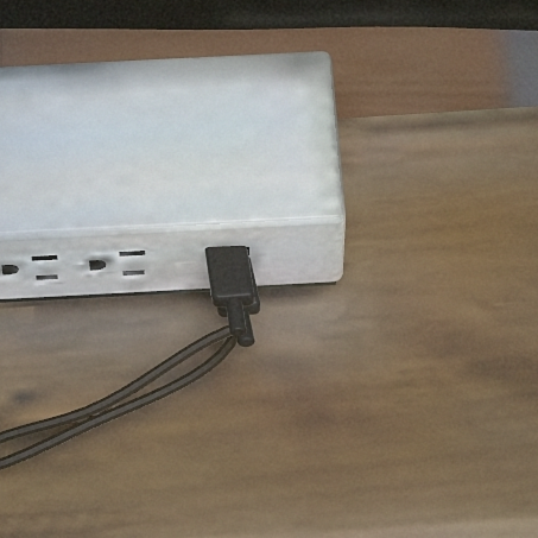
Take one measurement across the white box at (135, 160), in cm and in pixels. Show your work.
Real size ≈ 8.2 cm
Opposite edges: (130, 60), (142, 295)
Apparent size = √((142 − 130)² + (295 − 60)²) = 235 px
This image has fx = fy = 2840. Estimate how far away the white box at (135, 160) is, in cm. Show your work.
Distance from the camera = focal length × real size ÷ apparent size = 2840 × 8.2 ÷ 235 = 99.1 cm
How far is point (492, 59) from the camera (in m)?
1.122
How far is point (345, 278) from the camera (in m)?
1.005
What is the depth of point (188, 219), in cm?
96.3
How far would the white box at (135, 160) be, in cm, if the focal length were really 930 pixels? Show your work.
Distance from the camera = focal length × real size ÷ apparent size = 930 × 8.2 ÷ 235 = 32.5 cm
